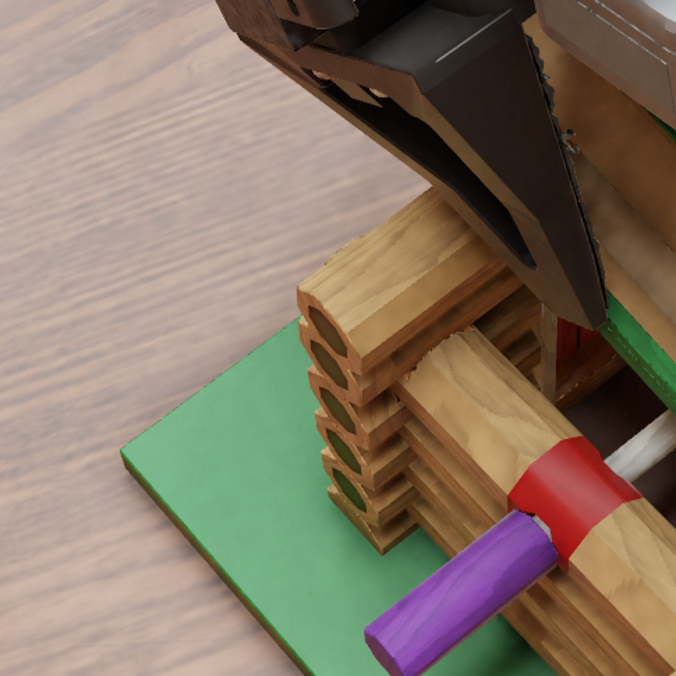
**Question:** What's the spatial distance between the wooden log wall at (x=423, y=279) and the pole at (x=423, y=612)?
Options: 45mm | 92mm | 64mm | 31mm
**Answer:** 64mm

**Question:** Quick one: depth of the wooden log wall at (x=423, y=279)?
Options: 221mm | 467mm | 105mm
**Answer:** 467mm

**Question:** I want to know how far the spot at (x=154, y=194) is from the spot at (x=57, y=464).
Options: 11mm | 21mm | 79mm | 41mm
**Answer:** 79mm

